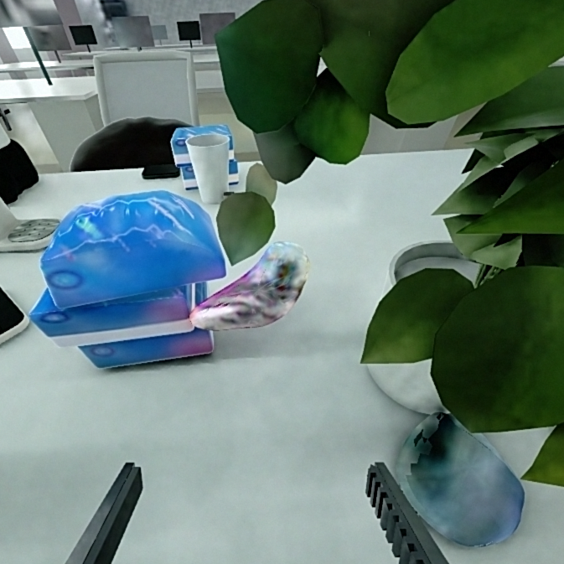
Q: To point the jaws dead-on at the tissue pack at (118, 265), how much should they move horizontally and vertically in the gripper's frame?
a) right 0.104 meters, down 0.075 meters
b) left 0.104 meters, down 0.075 meters
c) right 0.104 meters, up 0.075 meters
d) left 0.104 meters, up 0.075 meters
A: d
Q: Before grasping the teal oval shell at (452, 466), does the gripper need to go left?
a) Yes
b) No
A: b
Q: How far am I from the surface at (314, 17), measured at the fingertips?
a) 0.213 meters
b) 0.143 meters
A: a
Q: What's the along-axis gap between the gripper tips and the teal oval shell?
a) 0.081 meters
b) 0.052 meters
A: a
Q: Is the target, the surface at (233, 333), left or right of where the fingers are?
a) left
b) right
A: a
